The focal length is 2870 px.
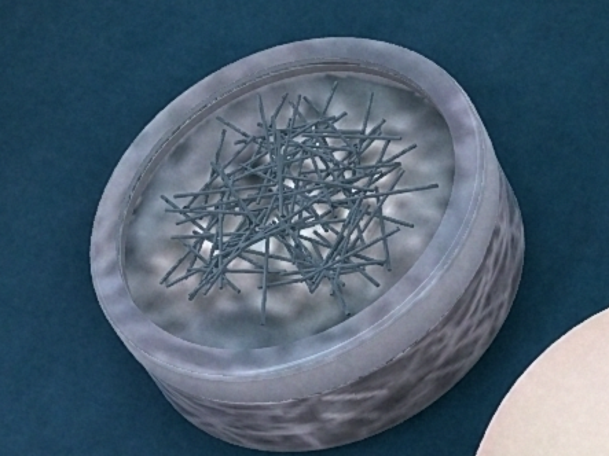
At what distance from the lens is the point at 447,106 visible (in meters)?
0.415

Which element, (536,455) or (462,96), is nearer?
(536,455)

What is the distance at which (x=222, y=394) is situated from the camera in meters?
0.404

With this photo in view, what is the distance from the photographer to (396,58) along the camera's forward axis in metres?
0.424

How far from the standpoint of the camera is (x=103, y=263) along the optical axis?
0.420 meters

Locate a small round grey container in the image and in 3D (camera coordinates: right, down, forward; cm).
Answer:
[325,419], at (0.3, 2.7, 40.6)

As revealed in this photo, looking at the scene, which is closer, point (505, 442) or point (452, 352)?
point (505, 442)

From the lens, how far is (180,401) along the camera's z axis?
0.417m

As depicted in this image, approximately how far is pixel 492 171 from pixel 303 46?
40 millimetres

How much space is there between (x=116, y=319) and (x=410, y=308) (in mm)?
45

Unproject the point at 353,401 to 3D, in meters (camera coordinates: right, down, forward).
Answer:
(0.007, 0.024, 0.404)

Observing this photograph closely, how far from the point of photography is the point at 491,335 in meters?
0.412

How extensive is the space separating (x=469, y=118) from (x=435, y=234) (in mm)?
20

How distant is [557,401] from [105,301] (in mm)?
104

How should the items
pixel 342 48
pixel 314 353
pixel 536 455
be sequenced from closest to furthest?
pixel 536 455, pixel 314 353, pixel 342 48

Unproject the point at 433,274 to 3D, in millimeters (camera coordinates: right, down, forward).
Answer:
(18, 6, 397)

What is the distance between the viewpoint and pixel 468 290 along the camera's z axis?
1.325 ft

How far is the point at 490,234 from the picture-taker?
40.6cm
